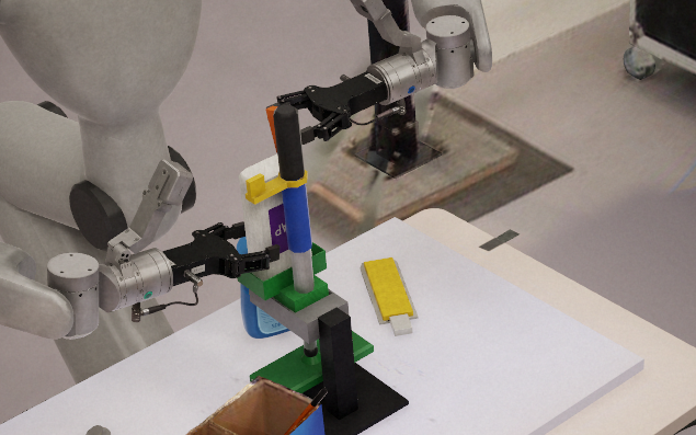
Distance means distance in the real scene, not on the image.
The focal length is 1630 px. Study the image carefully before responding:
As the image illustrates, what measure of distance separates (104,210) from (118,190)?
3.4cm

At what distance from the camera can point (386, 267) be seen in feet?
7.76

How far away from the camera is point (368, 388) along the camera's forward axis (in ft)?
7.04

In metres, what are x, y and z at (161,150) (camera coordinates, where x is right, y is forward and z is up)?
(-0.256, 2.238, 0.092)

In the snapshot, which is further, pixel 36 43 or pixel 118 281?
pixel 36 43

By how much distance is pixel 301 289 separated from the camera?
2048mm

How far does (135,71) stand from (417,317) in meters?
0.53

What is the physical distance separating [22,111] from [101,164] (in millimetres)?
336

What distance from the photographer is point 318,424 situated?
1899 mm

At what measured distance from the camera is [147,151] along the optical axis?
2.21 metres

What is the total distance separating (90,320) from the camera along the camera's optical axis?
187.7 cm

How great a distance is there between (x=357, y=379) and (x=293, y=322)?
0.16 meters

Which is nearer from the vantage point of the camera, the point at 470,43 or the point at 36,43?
the point at 36,43

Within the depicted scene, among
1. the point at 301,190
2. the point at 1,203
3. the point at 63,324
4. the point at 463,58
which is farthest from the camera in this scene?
the point at 1,203

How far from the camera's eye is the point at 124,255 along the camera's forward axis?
6.200 feet

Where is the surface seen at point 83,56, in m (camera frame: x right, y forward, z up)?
(-0.330, 2.036, 0.201)

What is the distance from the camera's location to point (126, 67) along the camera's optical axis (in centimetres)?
207.4
